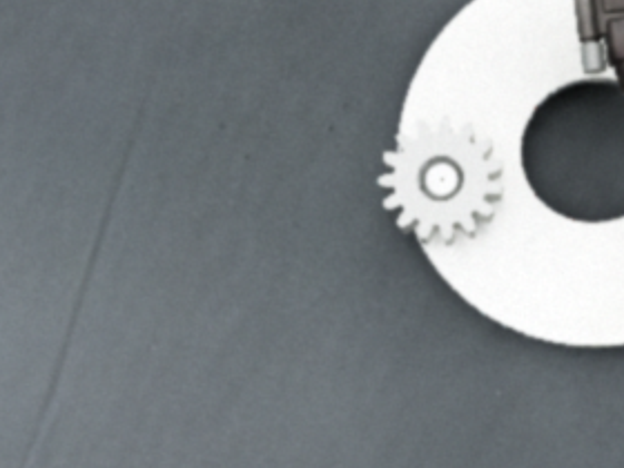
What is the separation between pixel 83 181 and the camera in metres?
0.588

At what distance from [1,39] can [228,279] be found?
127 mm

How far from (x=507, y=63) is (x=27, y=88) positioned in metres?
0.178

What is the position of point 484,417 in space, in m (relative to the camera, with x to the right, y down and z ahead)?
(0.062, 0.066, 0.565)

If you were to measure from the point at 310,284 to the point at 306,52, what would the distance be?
0.085 metres

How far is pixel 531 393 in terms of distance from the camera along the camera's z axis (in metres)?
0.564

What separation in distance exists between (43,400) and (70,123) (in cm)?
10.4

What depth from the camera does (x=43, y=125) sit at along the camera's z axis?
592 millimetres

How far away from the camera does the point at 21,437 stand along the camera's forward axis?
0.582 metres

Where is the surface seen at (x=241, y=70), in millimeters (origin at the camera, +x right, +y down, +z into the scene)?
(-26, -60, 585)

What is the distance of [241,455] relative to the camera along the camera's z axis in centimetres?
57.3

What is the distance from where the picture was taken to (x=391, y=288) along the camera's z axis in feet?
1.878

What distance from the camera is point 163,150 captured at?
0.586m

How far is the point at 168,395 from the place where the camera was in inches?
22.75
